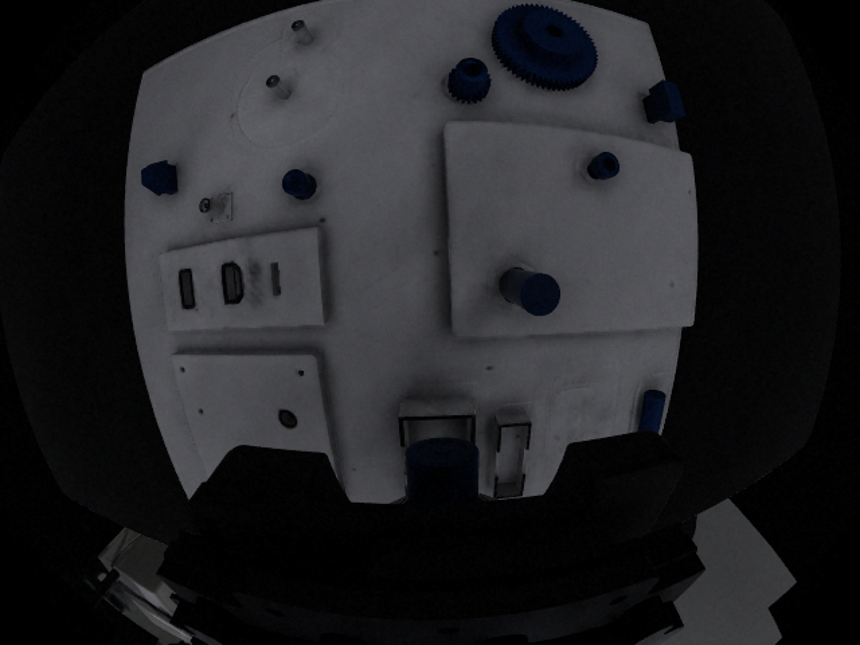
what is distance of the small blue fastener @ (601, 168) to the camera
Measure in centimetres.
Answer:
12.4 cm
Which gripper-frame move puts the fingers right at the blue stepped cylinder @ (298, 180), in centimetres?
Answer:
7.0 cm to the left / 15.1 cm up / 4.7 cm forward
In the image from the wrist camera, what shift lines the gripper up on the small blue fastener @ (601, 168), in centimetres?
Answer:
7.3 cm to the right / 15.7 cm up
